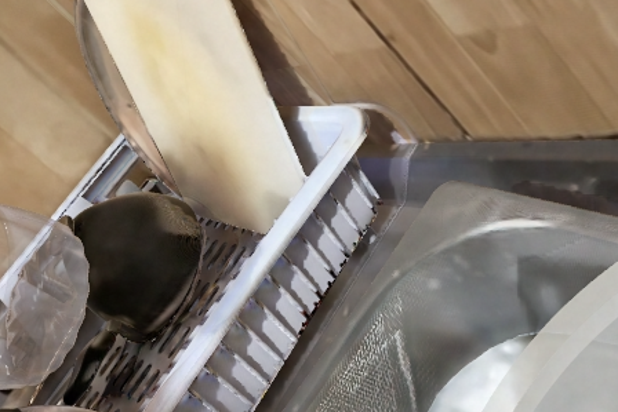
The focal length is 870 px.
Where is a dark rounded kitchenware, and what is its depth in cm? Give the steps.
Pixel: (131, 232)
Endpoints: (119, 195), (162, 325)
Size in the image = sqrt((162 - 119)^2 + (325 - 195)^2) = 137 px
Physical size ≈ 11.5 cm
Distance = focal length * physical size / size in the image = 870 * 11.5 / 137 = 73.0 cm
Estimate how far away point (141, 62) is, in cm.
72.1
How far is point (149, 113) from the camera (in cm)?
76.2
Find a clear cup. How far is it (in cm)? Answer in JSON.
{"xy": [21, 276], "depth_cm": 34.1}
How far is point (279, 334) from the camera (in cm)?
59.2
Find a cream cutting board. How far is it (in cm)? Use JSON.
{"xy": [218, 170], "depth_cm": 72.7}
